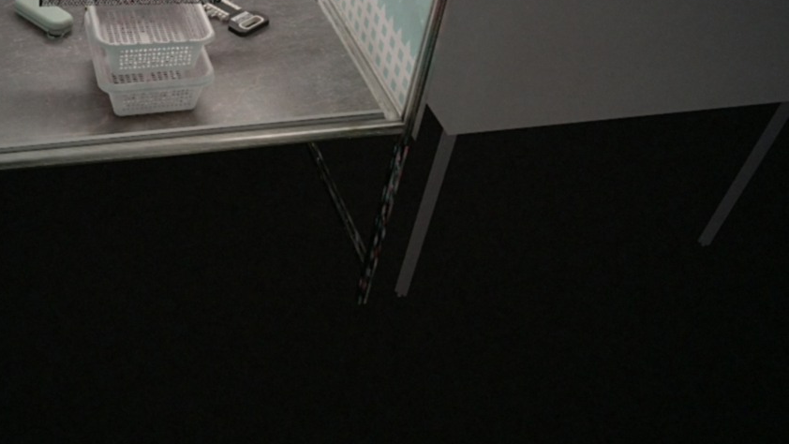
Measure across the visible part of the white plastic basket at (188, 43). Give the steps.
True size ≈ 26.6 cm
Edges: (94, 38), (214, 36)
Size in the image = √((214 - 94)² + (38 - 36)²) = 120 px
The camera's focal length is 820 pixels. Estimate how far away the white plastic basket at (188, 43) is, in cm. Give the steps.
Distance from the camera = focal length × true size / size in the image = 820 × 26.6 / 120 = 181.8 cm
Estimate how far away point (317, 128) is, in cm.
206.8
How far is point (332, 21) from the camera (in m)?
2.499
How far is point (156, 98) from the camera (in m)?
2.014
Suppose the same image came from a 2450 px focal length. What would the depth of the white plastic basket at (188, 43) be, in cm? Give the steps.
Distance from the camera = focal length × true size / size in the image = 2450 × 26.6 / 120 = 543.1 cm
